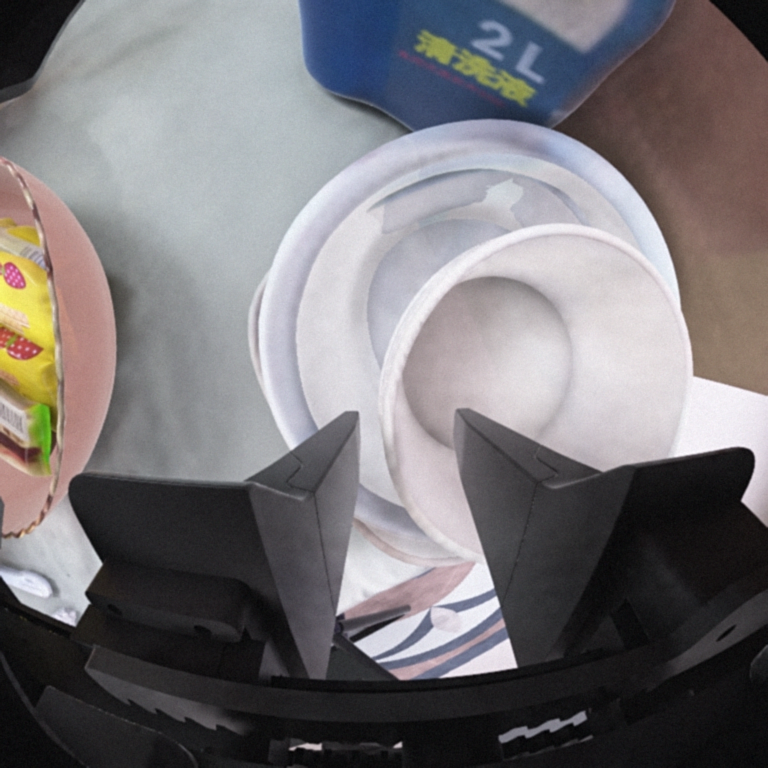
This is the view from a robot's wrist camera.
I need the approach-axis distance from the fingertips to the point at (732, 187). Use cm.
0.7 centimeters
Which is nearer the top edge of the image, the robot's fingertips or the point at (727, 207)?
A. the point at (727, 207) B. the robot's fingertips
A.
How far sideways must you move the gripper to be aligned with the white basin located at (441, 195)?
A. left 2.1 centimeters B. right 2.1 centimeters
B.
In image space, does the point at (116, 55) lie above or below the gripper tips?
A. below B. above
B.
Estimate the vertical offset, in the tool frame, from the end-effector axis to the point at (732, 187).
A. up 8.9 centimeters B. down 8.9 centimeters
A.
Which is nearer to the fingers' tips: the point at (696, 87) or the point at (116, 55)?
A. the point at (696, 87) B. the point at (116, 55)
A.
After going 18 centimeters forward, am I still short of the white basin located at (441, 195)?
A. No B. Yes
A.
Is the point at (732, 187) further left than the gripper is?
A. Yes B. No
B.
